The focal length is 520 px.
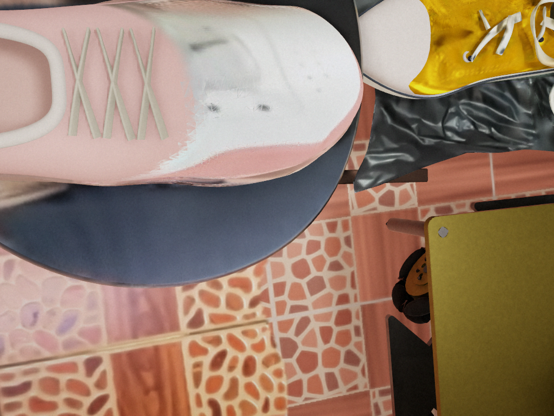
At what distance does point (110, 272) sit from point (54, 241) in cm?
4.3

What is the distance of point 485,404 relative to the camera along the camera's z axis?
64.0cm

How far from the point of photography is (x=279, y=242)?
15.60 inches

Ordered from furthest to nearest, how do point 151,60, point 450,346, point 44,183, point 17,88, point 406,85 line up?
point 450,346 > point 406,85 > point 44,183 > point 17,88 > point 151,60

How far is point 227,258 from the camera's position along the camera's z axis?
388 millimetres

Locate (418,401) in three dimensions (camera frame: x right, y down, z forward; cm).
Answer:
(20.8, 28.4, 77.0)

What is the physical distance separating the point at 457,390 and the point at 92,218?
1.592ft

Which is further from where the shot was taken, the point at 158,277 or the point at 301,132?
the point at 158,277

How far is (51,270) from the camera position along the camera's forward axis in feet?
1.199

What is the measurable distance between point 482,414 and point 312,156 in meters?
0.460

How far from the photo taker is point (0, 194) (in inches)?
13.93

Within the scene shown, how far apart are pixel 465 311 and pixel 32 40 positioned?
1.785 ft

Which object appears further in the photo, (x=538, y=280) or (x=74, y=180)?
(x=538, y=280)

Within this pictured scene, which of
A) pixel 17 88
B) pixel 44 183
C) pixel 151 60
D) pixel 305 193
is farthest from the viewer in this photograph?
pixel 305 193

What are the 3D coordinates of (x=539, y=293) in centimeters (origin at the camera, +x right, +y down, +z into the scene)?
(32.6, 10.6, 65.1)

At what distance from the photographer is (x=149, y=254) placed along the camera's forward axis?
0.375 meters

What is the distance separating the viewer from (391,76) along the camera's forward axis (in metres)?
0.421

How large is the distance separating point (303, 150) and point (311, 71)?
0.160ft

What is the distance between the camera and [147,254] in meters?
0.375

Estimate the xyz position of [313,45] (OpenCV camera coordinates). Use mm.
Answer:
(22, -99, 318)

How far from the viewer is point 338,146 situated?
0.398m

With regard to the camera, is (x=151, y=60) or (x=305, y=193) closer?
(x=151, y=60)

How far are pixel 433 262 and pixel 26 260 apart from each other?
0.440 m
